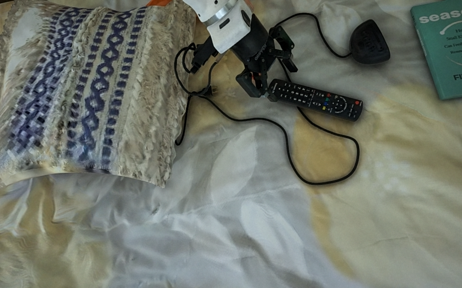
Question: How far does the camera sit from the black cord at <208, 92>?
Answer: 67.8 cm

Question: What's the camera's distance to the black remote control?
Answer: 59.7 cm

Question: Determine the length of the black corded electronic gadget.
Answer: 9.6 cm

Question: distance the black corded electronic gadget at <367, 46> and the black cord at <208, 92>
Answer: 38.1 cm

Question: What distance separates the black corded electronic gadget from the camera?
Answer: 59.2 cm

